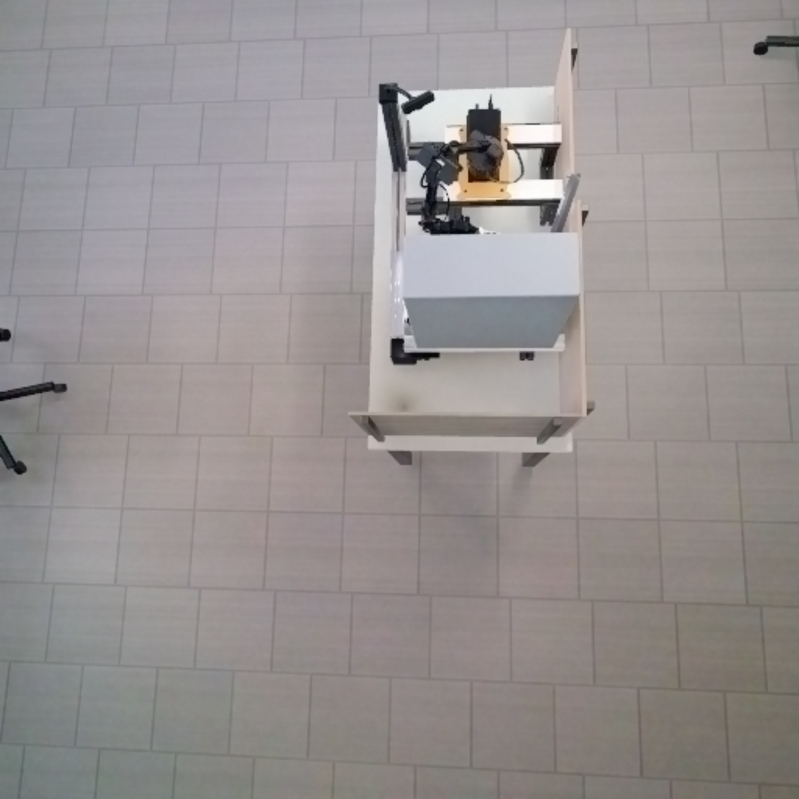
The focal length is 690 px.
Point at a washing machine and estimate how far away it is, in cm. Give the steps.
Position in the image: (437, 289)
Edges: (402, 290), (580, 290)
Span in pixels = 580 − 402 = 178 px
Physical span ≈ 37.5 cm
Depth = focal length × physical span ÷ span in pixels = 690 × 37.5 ÷ 178 = 145.4 cm
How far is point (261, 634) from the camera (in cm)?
270.2
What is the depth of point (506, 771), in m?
2.54
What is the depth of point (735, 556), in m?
2.60
